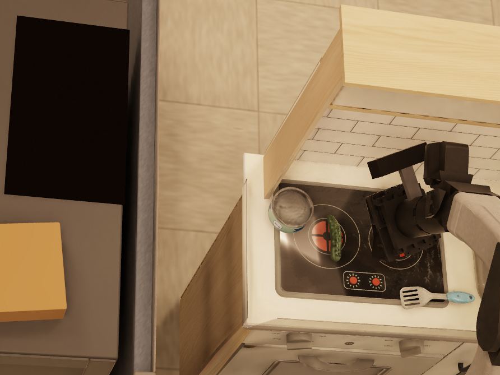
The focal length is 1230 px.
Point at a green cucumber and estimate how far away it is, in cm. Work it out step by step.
Location: (335, 230)
Opposite edges: (333, 216), (337, 261)
Size in pixels = sqrt((337 - 333)**2 + (261 - 216)**2) = 45 px
Physical size ~ 7.3 cm
Depth = focal length * physical size / size in pixels = 1230 * 7.3 / 45 = 199.5 cm
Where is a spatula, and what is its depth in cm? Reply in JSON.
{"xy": [425, 296], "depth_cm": 189.2}
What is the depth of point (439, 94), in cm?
154.0
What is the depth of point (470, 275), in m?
1.951
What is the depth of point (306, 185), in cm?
192.8
